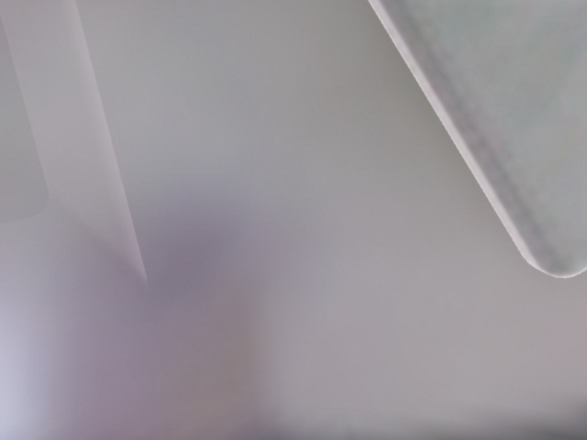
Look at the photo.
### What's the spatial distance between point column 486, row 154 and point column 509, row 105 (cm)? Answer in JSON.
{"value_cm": 1.4}

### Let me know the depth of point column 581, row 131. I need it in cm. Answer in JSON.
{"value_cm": 19.2}

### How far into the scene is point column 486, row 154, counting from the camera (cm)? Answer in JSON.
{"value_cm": 19.5}

